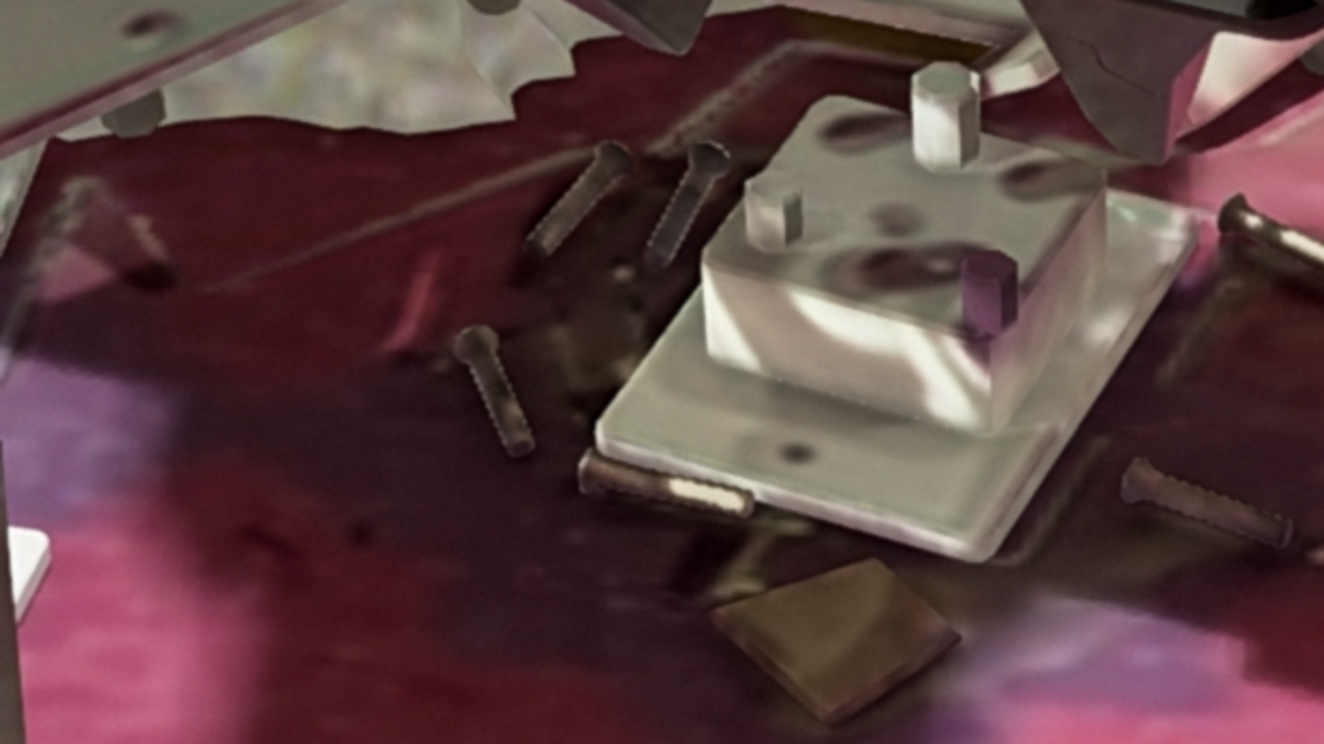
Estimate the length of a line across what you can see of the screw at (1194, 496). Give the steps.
Actual size ≈ 1.7 cm
Endpoints: (1125, 476), (1291, 526)
Apparent size = √((1291 - 1125)² + (526 - 476)²) = 173 px
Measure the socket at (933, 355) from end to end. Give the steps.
Actual size ≈ 4.0 cm
Endpoints: (723, 222), (1068, 440)
Apparent size = √((1068 - 723)² + (440 - 222)²) = 408 px
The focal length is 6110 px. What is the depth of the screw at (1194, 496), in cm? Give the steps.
Depth = focal length × actual size / apparent size = 6110 × 1.7 / 173 = 60.0 cm
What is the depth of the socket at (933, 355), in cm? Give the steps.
Depth = focal length × actual size / apparent size = 6110 × 4.0 / 408 = 59.9 cm
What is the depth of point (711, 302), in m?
0.60
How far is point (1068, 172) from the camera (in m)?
0.60
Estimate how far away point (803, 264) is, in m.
0.59
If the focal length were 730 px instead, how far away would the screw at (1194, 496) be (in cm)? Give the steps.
Depth = focal length × actual size / apparent size = 730 × 1.7 / 173 = 7.2 cm
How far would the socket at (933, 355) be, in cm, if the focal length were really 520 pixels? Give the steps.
Depth = focal length × actual size / apparent size = 520 × 4.0 / 408 = 5.1 cm
